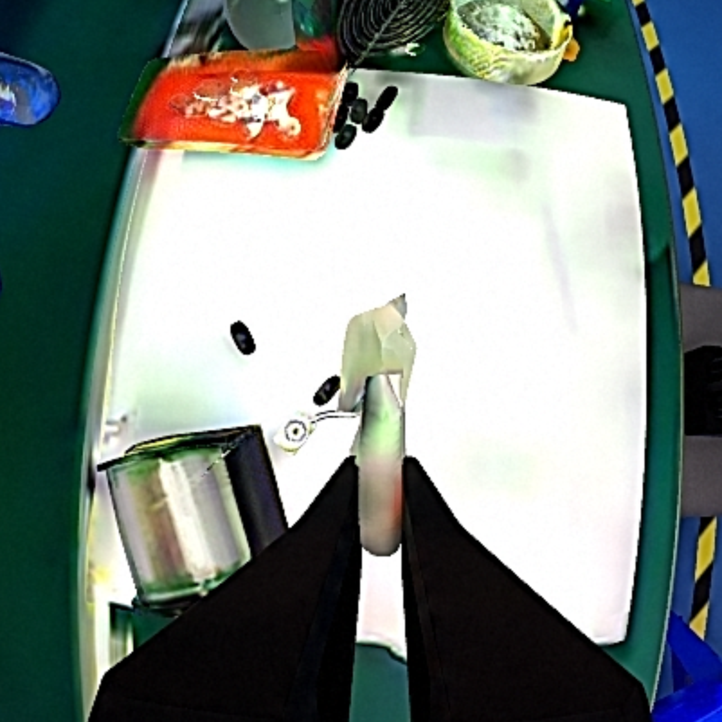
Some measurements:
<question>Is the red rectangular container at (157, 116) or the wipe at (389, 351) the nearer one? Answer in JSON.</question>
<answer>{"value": "wipe"}</answer>
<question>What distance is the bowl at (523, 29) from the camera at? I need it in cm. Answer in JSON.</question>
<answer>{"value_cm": 32}</answer>
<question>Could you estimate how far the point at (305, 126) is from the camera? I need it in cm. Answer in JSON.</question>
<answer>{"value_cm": 34}</answer>
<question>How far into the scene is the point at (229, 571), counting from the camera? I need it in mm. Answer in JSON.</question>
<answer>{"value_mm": 220}</answer>
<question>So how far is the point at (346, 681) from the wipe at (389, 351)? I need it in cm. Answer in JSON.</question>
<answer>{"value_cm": 7}</answer>
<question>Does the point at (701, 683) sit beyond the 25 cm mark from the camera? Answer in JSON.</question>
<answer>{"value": true}</answer>
